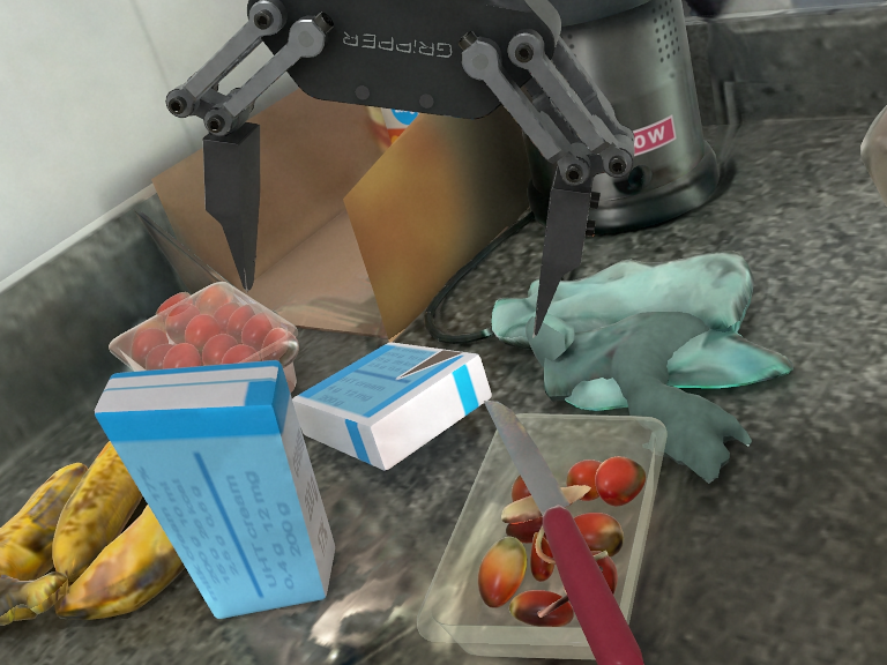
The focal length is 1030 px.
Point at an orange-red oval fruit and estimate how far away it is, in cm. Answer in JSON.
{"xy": [493, 569], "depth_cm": 46.5}
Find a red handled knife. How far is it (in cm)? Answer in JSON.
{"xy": [579, 568], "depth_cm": 42.2}
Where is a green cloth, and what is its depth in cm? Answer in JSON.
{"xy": [603, 353], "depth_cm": 58.2}
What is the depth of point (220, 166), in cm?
33.8
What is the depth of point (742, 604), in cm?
43.9
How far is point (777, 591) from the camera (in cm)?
44.0
